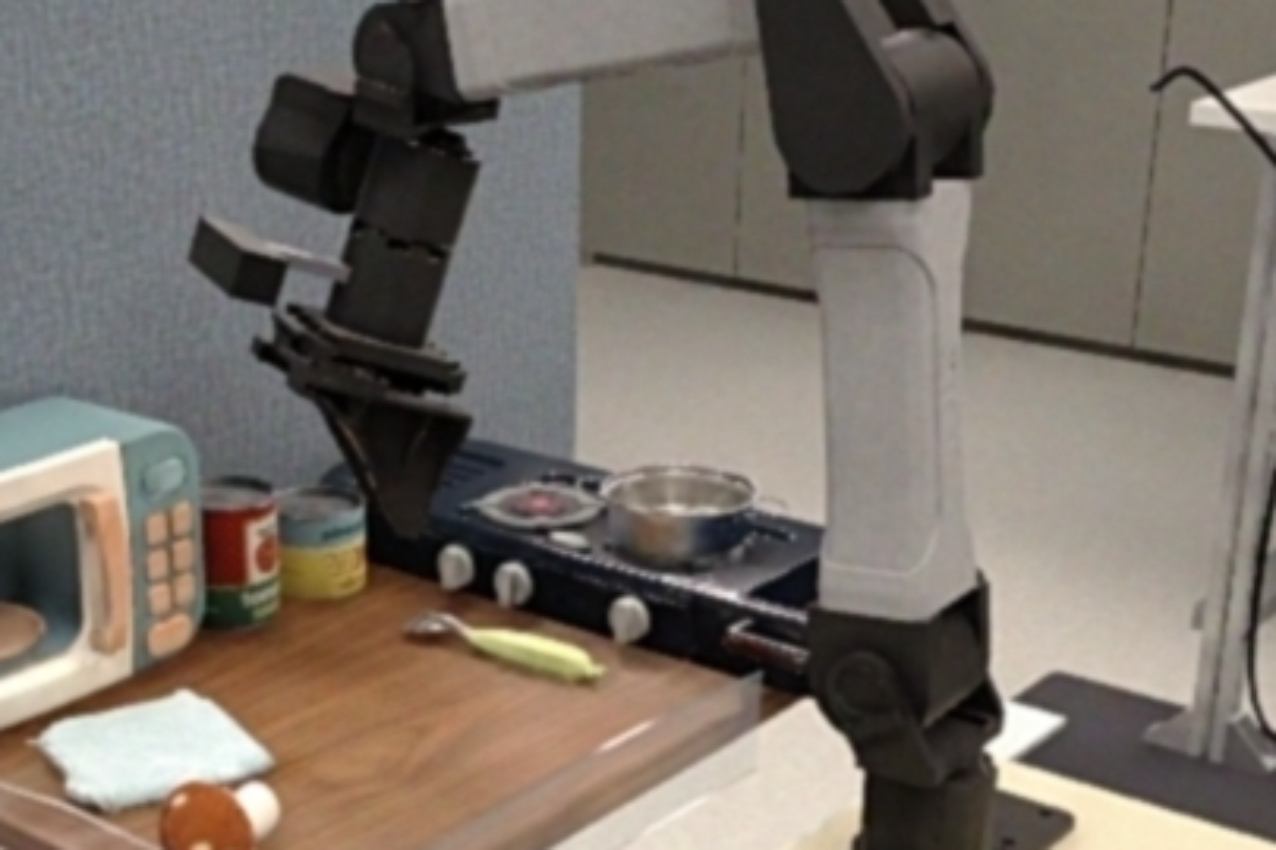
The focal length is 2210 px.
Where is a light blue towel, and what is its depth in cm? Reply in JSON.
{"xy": [127, 763], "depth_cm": 120.9}
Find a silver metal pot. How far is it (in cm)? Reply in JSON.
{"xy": [653, 502], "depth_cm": 145.1}
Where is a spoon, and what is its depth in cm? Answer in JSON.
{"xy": [502, 646], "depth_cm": 134.9}
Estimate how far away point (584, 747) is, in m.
1.245
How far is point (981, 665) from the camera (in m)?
1.060
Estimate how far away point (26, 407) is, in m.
1.356
